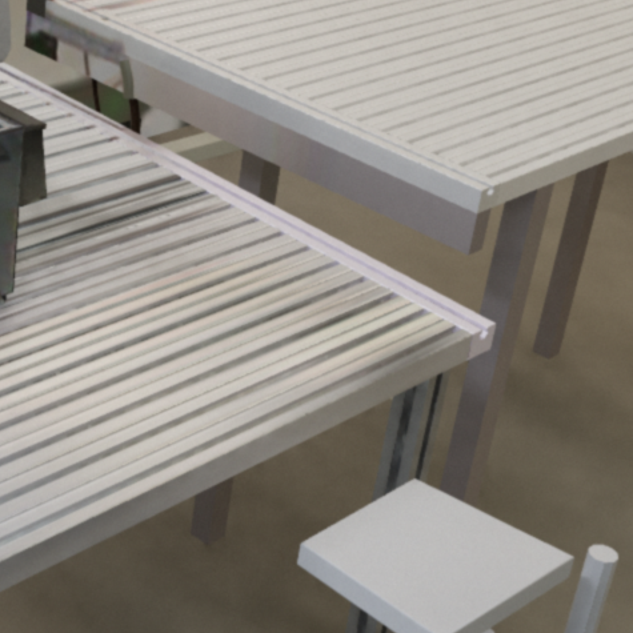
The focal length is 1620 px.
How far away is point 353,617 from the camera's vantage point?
182.6 centimetres

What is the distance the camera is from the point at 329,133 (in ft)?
6.63

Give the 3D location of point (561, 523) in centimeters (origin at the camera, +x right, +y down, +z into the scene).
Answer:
(42.2, 35.7, 281.3)

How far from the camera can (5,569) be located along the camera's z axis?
3.882 ft

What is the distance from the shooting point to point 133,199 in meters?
1.76

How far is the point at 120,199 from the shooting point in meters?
1.77

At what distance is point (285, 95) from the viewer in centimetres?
208.2

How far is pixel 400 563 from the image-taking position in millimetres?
1382

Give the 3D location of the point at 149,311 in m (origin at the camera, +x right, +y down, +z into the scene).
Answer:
(-0.160, -0.005, 1.543)

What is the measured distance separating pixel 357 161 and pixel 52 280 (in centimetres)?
55.8

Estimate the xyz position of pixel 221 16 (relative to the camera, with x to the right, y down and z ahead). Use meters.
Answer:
(-0.136, -0.431, 2.328)

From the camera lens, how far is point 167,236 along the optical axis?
1692mm

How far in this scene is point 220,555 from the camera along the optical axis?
2581 mm
